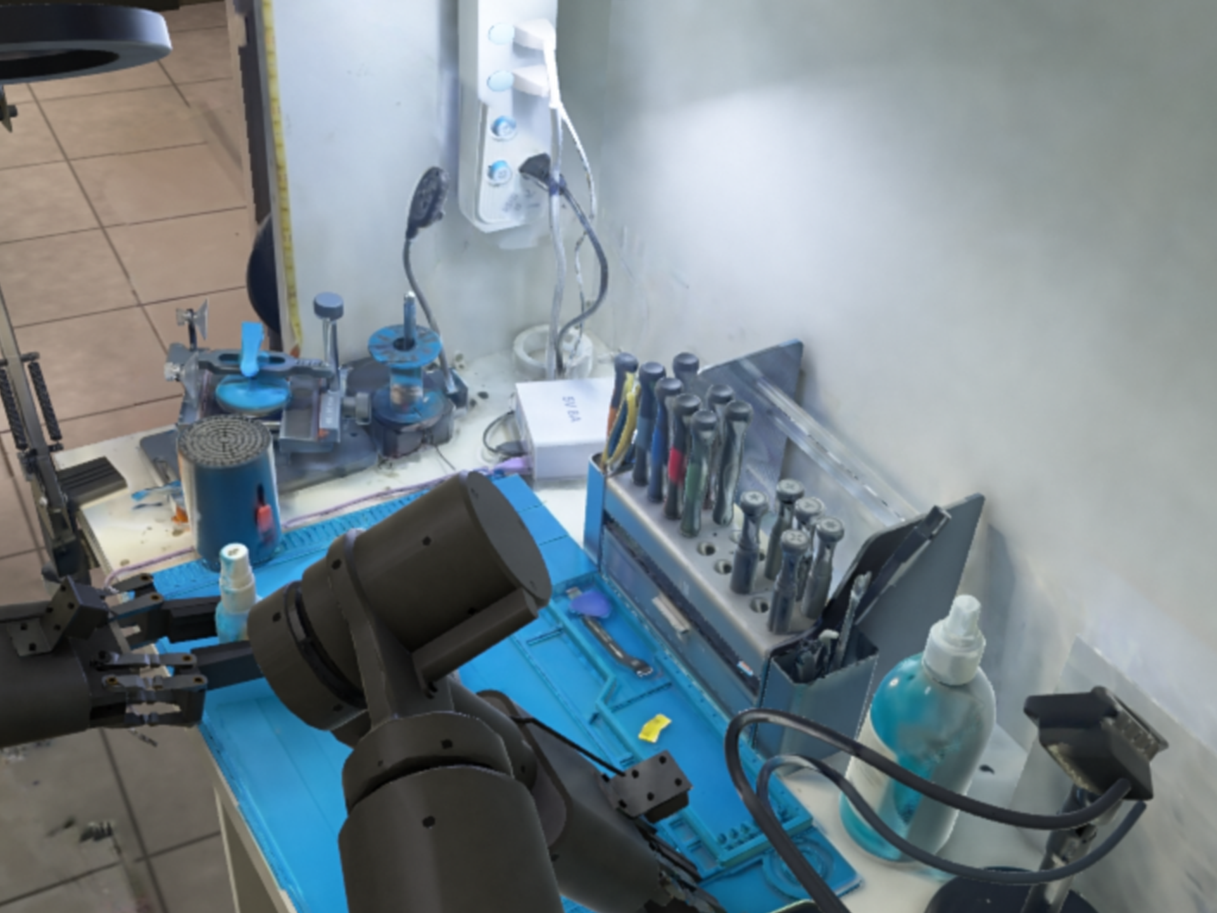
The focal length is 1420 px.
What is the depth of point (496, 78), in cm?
106.1
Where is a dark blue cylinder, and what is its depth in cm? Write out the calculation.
Pixel: (244, 503)
Opposite edges: (184, 494), (275, 485)
Apparent size = √((275 - 184)² + (494 - 485)²) = 91 px
Real size ≈ 6.1 cm
Distance = focal length × real size / apparent size = 1420 × 6.1 / 91 = 95.2 cm
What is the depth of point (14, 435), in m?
1.002
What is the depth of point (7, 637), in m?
0.806
